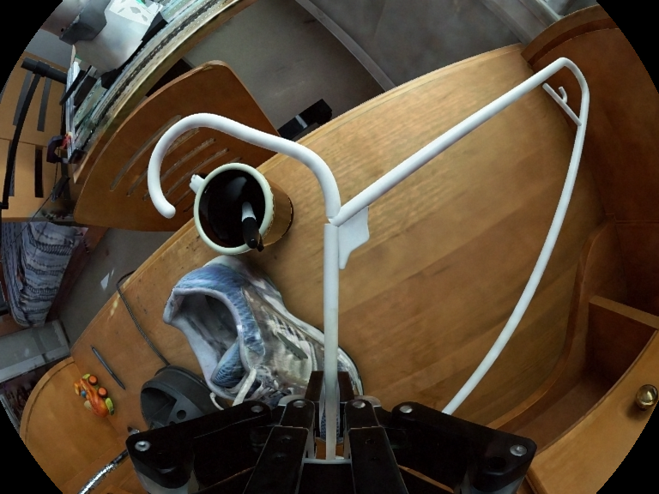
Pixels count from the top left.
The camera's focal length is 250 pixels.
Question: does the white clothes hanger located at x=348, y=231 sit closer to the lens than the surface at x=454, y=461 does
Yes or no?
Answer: No.

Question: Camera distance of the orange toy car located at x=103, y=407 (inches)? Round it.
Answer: 13 inches.

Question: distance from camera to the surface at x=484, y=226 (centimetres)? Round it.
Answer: 24 centimetres.

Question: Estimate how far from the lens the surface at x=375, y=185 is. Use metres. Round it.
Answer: 0.11 metres.

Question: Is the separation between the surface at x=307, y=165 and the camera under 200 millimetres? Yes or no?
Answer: Yes.

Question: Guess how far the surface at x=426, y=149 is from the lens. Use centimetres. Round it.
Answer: 10 centimetres.

